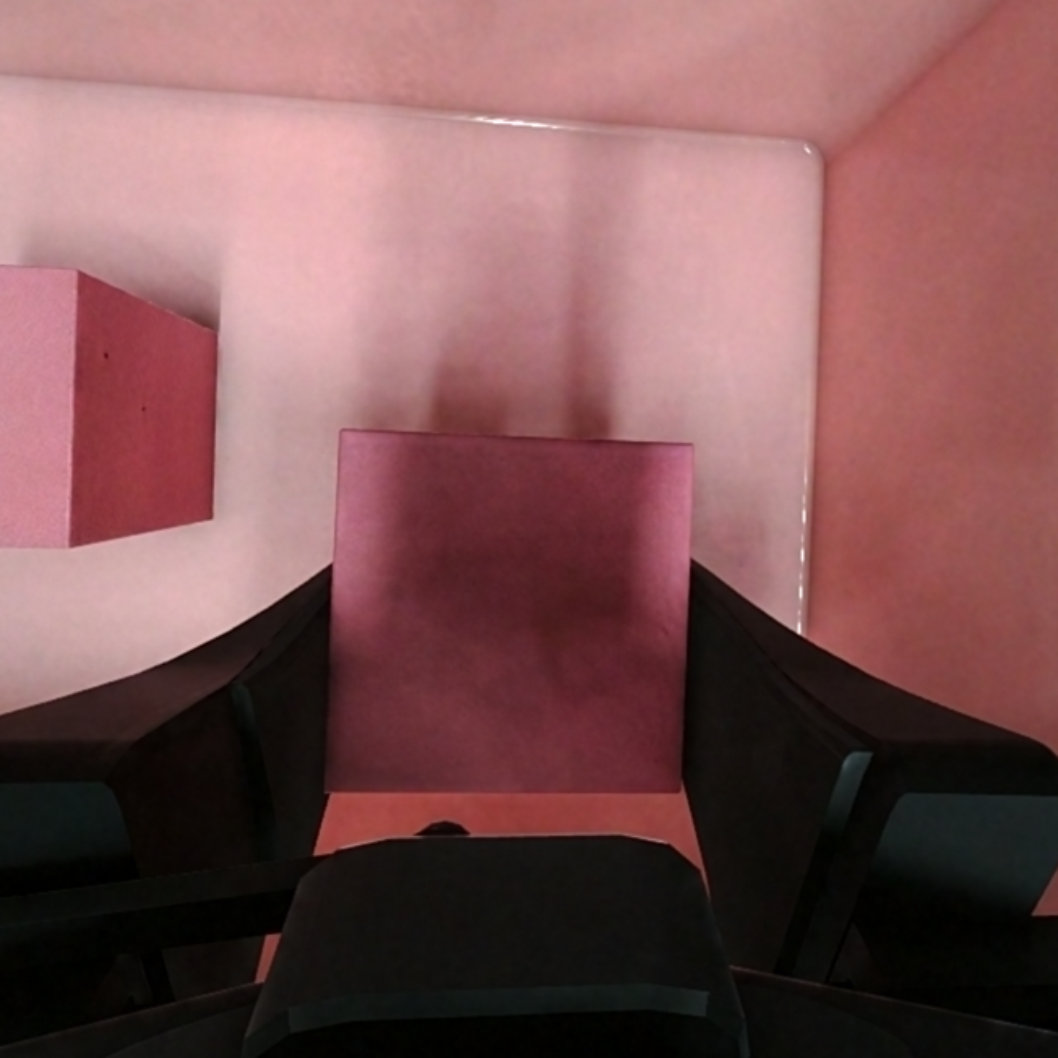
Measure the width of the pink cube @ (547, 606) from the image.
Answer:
I'd estimate 59 millimeters.
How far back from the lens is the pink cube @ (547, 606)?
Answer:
Roughly 93 millimeters from the viewpoint.
